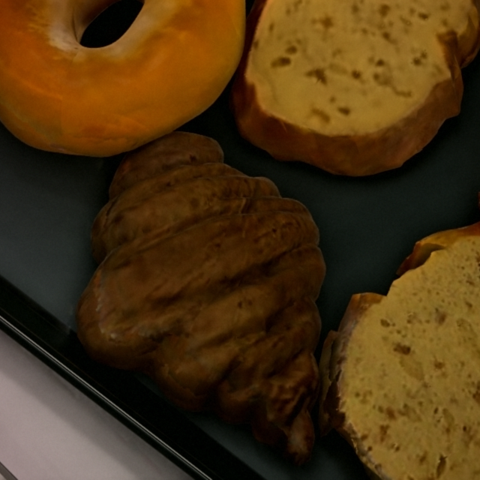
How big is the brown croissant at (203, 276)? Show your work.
Actual span ≈ 8.1 cm
Endpoints: (93, 221), (319, 335)
Span in the image = sqrt((319 - 93)^2 + (335 - 221)^2) = 253 px
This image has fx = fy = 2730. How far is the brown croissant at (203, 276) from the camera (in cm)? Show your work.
Depth = focal length * actual span / span in the image = 2730 * 8.1 / 253 = 87.4 cm
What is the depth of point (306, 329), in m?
0.859
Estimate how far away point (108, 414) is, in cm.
87.1
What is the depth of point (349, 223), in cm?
90.6
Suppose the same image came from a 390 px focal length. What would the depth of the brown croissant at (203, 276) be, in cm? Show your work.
Depth = focal length * actual span / span in the image = 390 * 8.1 / 253 = 12.5 cm
